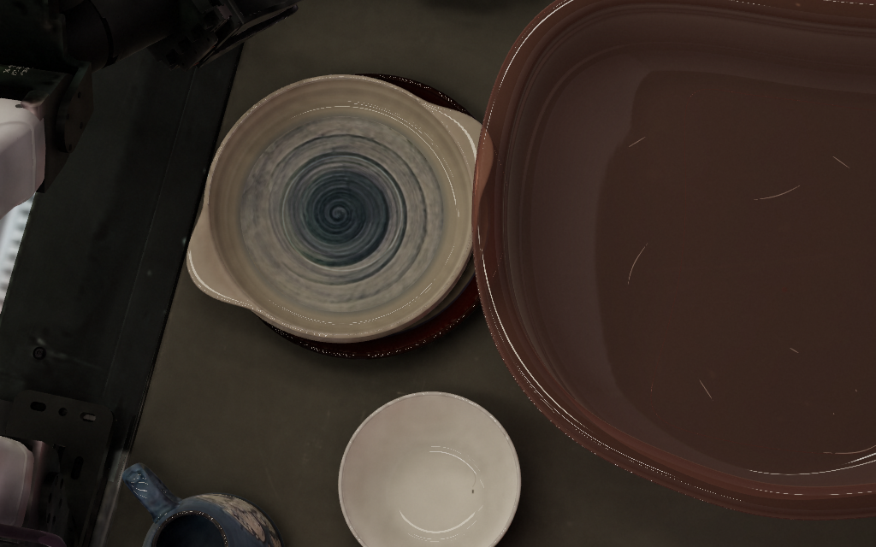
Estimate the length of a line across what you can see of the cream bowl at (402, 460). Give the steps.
True size ≈ 11.7 cm
Edge pixels: (339, 469), (519, 469)
Size in the image = 519 - 339 = 180 px
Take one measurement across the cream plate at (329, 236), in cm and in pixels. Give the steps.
True size ≈ 19.0 cm
Edge pixels: (305, 338), (377, 79)
Size in the image = sqrt((377 - 305)^2 + (338 - 79)^2) = 269 px
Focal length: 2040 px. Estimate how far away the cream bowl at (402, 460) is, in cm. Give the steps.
Distance = focal length * true size / size in the image = 2040 * 11.7 / 180 = 132.6 cm
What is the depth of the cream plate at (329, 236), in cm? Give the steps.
Distance = focal length * true size / size in the image = 2040 * 19.0 / 269 = 144.1 cm
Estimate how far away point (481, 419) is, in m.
1.334
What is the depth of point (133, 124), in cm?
145.0
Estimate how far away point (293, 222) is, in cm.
140.4
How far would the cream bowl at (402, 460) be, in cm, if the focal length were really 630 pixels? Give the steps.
Distance = focal length * true size / size in the image = 630 * 11.7 / 180 = 41.0 cm
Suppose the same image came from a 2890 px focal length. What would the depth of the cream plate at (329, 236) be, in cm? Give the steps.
Distance = focal length * true size / size in the image = 2890 * 19.0 / 269 = 204.1 cm
